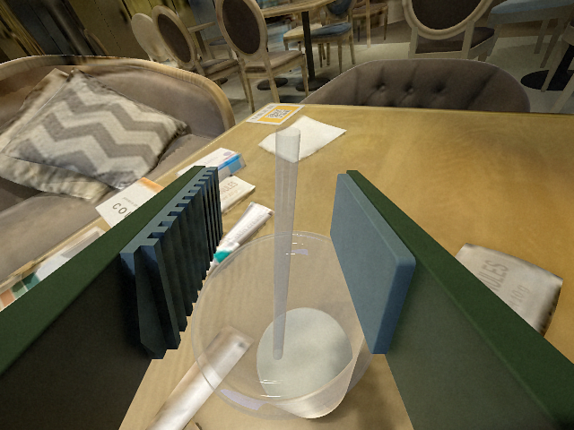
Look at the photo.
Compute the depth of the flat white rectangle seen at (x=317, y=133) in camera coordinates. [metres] 0.47 m
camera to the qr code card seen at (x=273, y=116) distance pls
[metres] 0.58 m
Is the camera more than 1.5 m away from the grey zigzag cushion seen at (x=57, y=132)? no
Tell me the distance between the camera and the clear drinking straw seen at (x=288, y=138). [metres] 0.07 m
